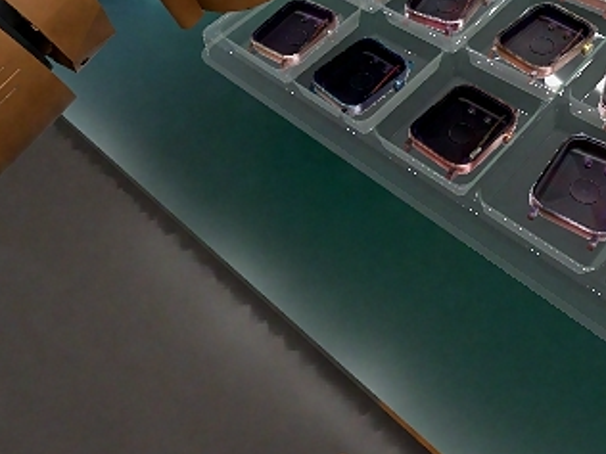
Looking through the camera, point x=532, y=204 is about 19.3 centimetres away.
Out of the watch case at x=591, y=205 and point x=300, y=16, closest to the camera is the watch case at x=591, y=205.
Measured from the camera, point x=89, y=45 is 17.2 centimetres away.
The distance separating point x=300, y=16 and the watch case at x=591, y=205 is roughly 19.8 centimetres.
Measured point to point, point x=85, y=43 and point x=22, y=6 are 2.2 centimetres apart.
